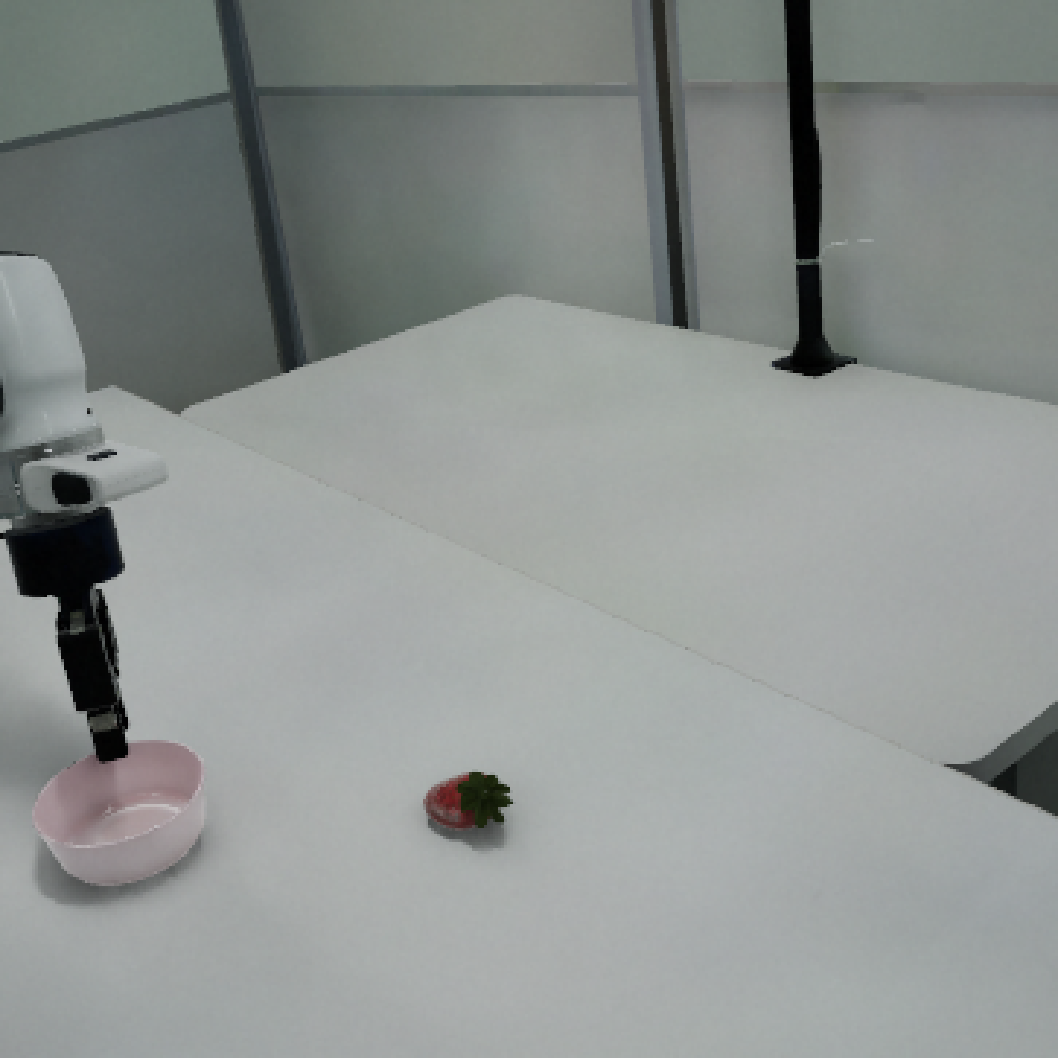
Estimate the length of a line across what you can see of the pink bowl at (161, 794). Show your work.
True span ≈ 11.4 cm
Edges: (49, 850), (203, 774)
Span in the image = √((203 - 49)² + (850 - 774)²) = 172 px
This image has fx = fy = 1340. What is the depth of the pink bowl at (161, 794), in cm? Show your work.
Depth = focal length × true span / span in the image = 1340 × 11.4 / 172 = 88.8 cm
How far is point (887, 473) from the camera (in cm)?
131.6
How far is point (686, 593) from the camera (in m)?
1.158
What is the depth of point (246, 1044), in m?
0.759
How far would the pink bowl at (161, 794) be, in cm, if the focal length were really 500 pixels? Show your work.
Depth = focal length × true span / span in the image = 500 × 11.4 / 172 = 33.1 cm
